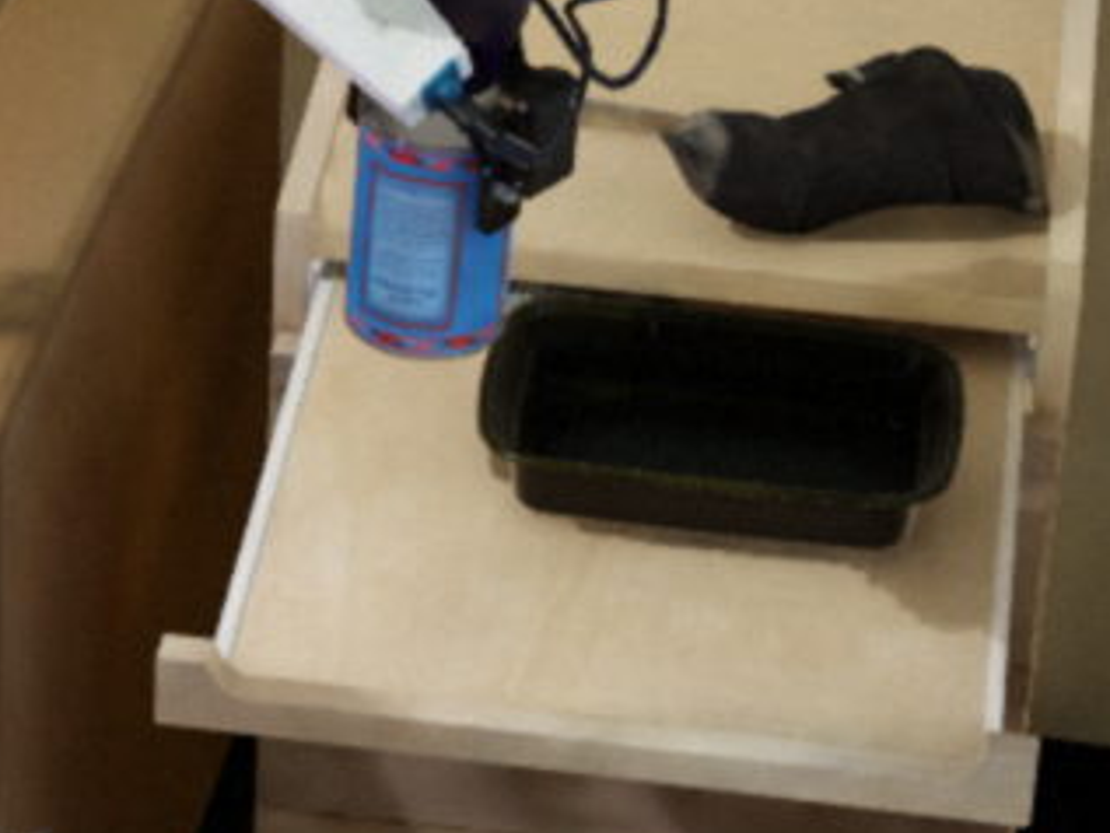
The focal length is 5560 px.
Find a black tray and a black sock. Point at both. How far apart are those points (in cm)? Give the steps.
Black tray: at (859, 477), depth ≈ 259.4 cm
Black sock: at (852, 148), depth ≈ 270.0 cm
Offset across the image ≈ 15.6 cm
Depth offset = 270.0 − 259.4 = 10.6 cm
Total distance = √(offset across the image² + depth offset²) = √(15.6² + 10.6²) = 18.9 cm
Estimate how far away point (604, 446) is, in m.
2.609
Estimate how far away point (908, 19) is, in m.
2.910
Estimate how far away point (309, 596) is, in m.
2.503
